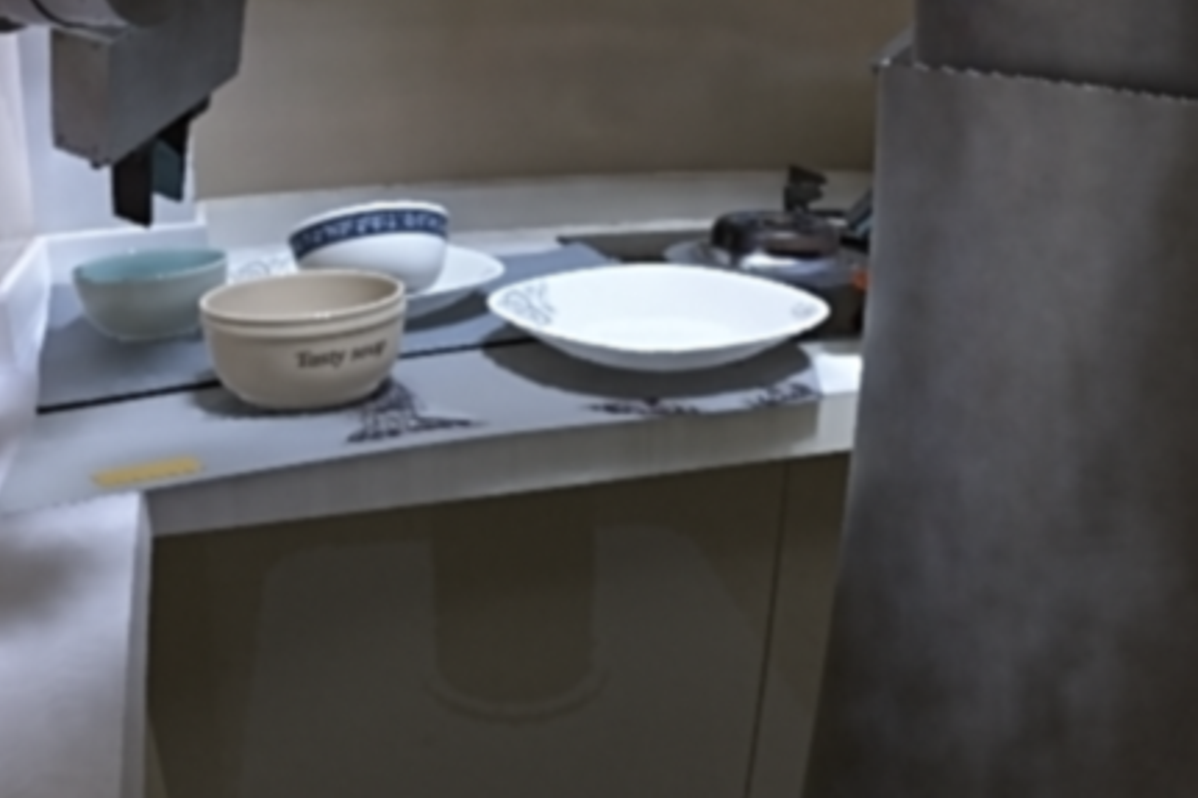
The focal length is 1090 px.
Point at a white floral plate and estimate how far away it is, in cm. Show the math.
Pixel: (674, 332)
Edges: (497, 316), (824, 316)
Size in pixels = 824 - 497 = 327 px
True size ≈ 21.4 cm
Distance = focal length · true size / size in pixels = 1090 · 21.4 / 327 = 71.3 cm
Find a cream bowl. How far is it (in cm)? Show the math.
Pixel: (254, 348)
Edges: (206, 339), (402, 339)
Size in pixels = 402 - 206 = 196 px
True size ≈ 11.5 cm
Distance = focal length · true size / size in pixels = 1090 · 11.5 / 196 = 64.0 cm
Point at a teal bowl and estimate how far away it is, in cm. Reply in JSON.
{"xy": [129, 307], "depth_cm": 72.8}
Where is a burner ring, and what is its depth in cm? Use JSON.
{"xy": [724, 234], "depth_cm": 94.0}
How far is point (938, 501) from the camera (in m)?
0.271
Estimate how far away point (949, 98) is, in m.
0.239
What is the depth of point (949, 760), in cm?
28.3
